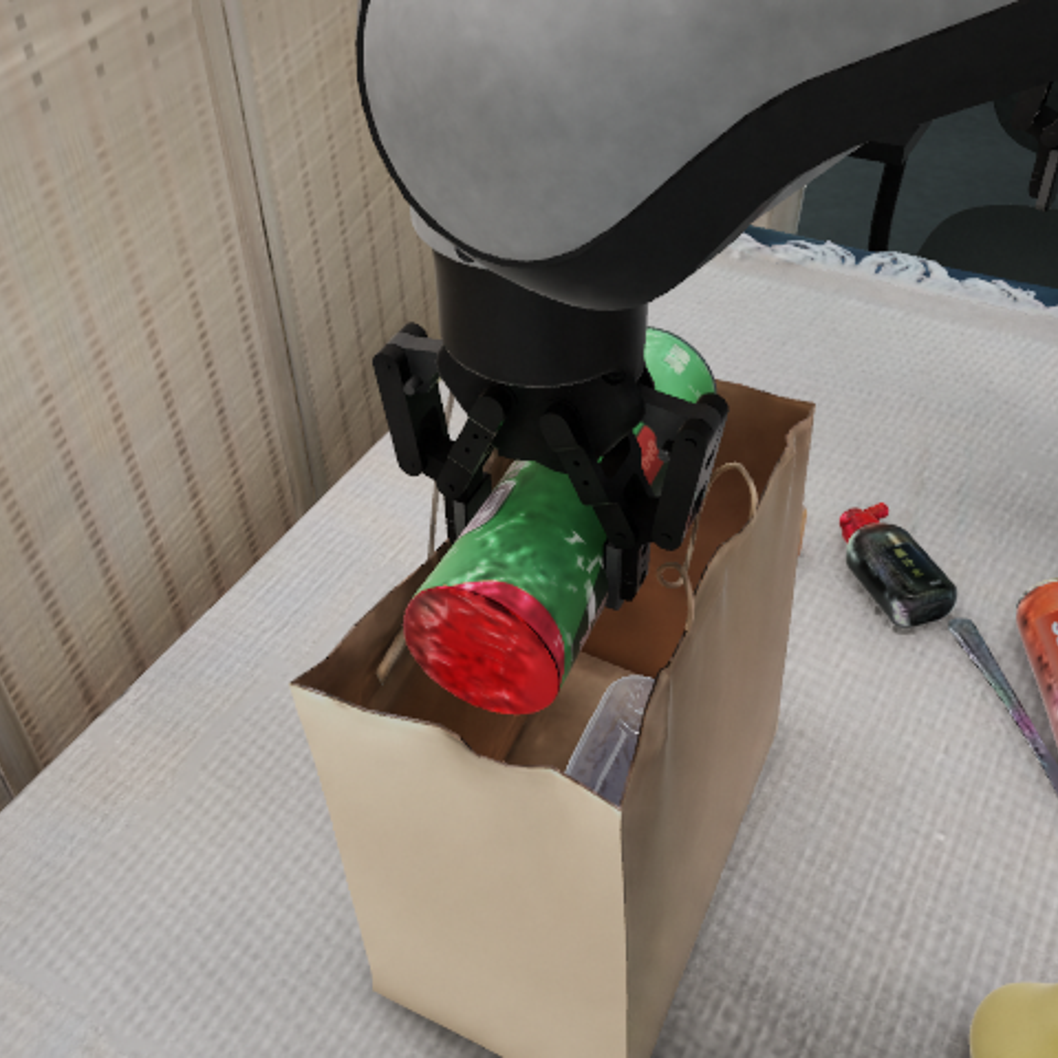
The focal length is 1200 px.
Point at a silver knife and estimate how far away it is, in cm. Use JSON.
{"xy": [966, 642], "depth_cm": 83.8}
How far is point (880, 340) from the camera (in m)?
1.130
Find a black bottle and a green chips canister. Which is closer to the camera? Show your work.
Black bottle: at (900, 574), depth ≈ 85.0 cm
Green chips canister: at (488, 589), depth ≈ 44.6 cm
Compare the depths: 44.6 < 85.0
Closer: green chips canister
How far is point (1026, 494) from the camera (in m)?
0.956
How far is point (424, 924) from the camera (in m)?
0.583
